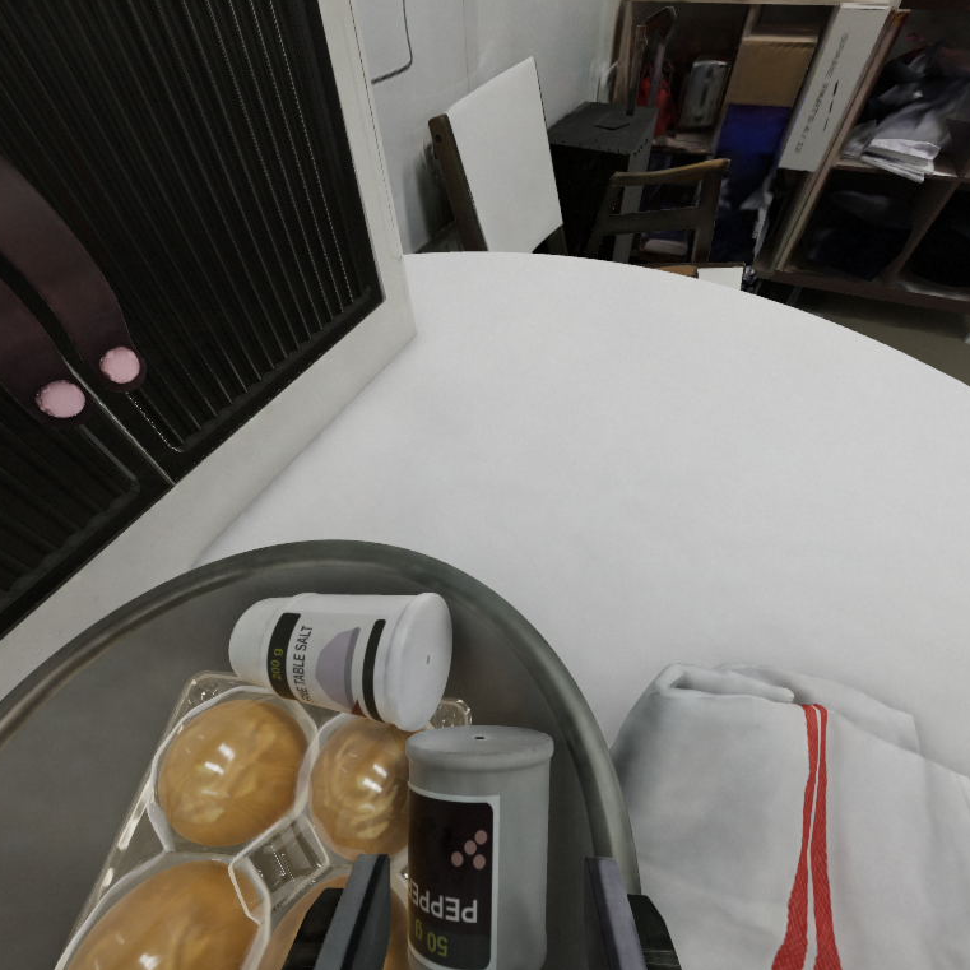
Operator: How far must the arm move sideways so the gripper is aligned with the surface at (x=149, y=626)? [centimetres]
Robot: Left 12.1 cm.
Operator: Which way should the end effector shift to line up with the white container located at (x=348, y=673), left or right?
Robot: Left.
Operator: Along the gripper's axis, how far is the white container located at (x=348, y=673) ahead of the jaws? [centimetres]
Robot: ~3.7 cm.
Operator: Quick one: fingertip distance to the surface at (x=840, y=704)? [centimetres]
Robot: ~16.8 cm.
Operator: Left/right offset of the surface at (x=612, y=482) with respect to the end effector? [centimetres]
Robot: Right 7.8 cm.
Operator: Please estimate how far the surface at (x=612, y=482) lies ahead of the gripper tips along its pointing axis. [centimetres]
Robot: ~19.9 cm.
